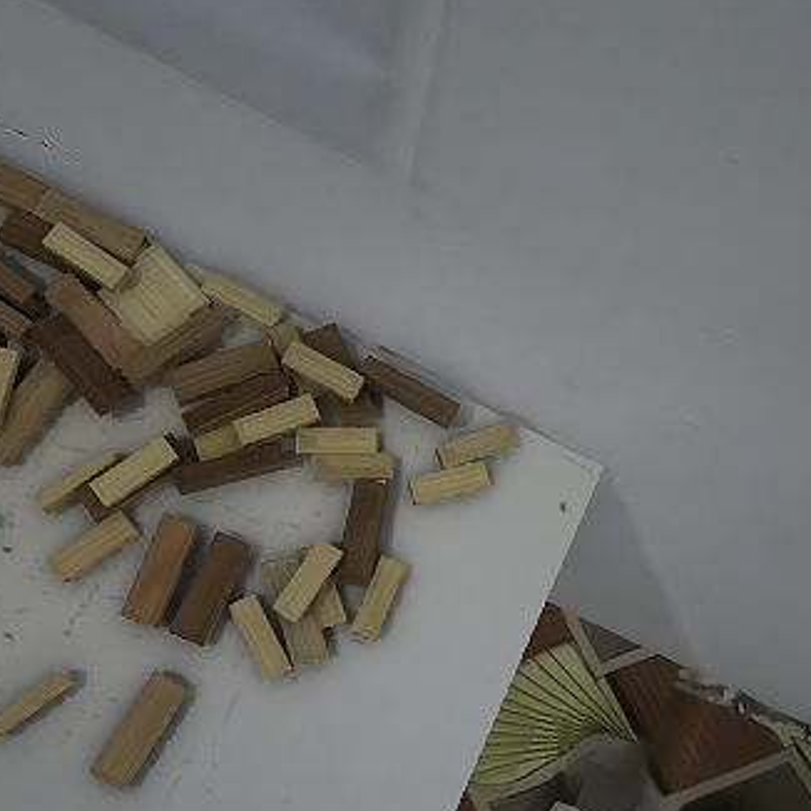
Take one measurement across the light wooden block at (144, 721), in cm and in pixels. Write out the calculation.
Physical span ≈ 6.6 cm
Opposite edges: (107, 780), (172, 679)
Span in pixels = √((172 - 107)² + (780 - 679)²) = 120 px
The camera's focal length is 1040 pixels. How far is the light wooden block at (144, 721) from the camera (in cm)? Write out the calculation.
Depth = focal length · physical span / span in pixels = 1040 · 6.6 / 120 = 57.2 cm
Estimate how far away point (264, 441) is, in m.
0.658
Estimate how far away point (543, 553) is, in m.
0.684
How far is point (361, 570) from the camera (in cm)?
64.6
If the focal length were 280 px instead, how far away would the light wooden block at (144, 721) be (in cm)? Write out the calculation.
Depth = focal length · physical span / span in pixels = 280 · 6.6 / 120 = 15.4 cm
